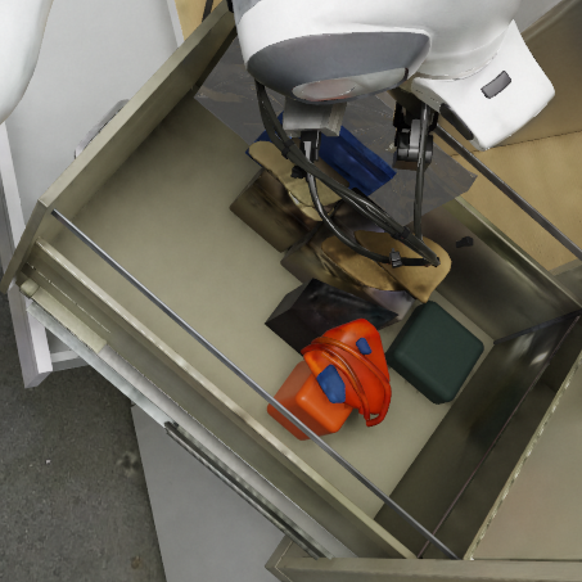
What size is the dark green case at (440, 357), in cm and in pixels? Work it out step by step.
Actual size ~ 8.9 cm
Edge pixels: (403, 326), (466, 379)
Apparent size = sqrt((466 - 403)**2 + (379 - 326)**2) = 82 px
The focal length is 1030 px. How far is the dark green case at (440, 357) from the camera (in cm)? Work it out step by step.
Distance from the camera = focal length * actual size / apparent size = 1030 * 8.9 / 82 = 111.8 cm
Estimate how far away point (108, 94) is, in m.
1.470
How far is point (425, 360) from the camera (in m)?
1.133
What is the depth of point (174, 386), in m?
0.991
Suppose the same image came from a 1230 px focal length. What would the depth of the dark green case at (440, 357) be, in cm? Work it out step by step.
Distance from the camera = focal length * actual size / apparent size = 1230 * 8.9 / 82 = 133.5 cm
